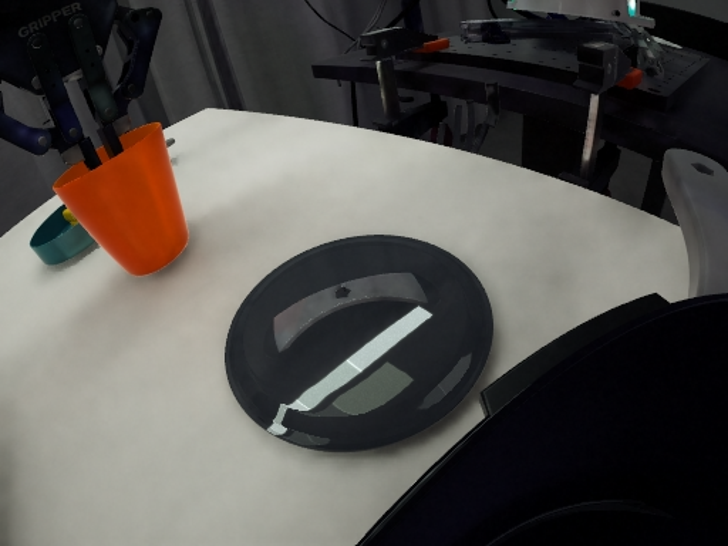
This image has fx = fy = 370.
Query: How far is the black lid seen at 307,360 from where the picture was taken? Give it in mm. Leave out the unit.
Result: 127
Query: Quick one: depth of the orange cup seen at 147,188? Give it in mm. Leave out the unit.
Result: 175
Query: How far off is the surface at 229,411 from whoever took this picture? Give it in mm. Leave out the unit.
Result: 128
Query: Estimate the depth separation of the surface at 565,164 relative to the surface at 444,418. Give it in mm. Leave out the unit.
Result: 245
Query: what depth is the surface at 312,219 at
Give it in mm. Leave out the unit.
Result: 218
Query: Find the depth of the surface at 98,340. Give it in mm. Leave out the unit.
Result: 171
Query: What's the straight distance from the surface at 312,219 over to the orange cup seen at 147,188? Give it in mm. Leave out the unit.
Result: 100
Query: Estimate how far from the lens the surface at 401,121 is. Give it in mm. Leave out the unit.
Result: 348
